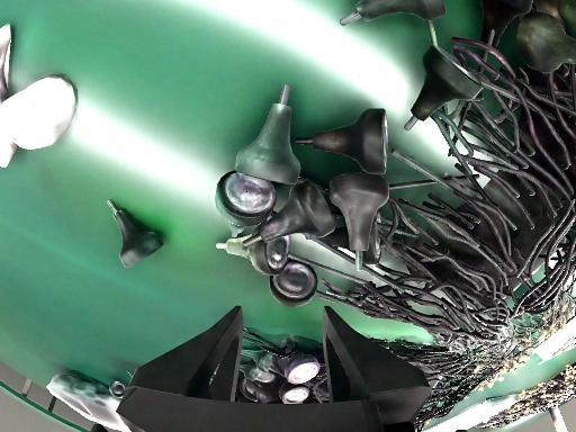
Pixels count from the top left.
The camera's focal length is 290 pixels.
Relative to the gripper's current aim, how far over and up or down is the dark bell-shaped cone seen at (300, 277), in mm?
right 10mm; up 14mm
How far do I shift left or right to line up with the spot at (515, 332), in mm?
right 248mm
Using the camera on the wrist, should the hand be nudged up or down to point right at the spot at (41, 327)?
down
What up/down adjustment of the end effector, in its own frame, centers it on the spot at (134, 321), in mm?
down 60mm
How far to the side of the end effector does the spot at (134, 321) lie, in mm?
left 129mm
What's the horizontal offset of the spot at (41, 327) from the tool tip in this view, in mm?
left 312mm
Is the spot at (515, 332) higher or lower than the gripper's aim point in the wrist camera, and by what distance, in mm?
down 97mm
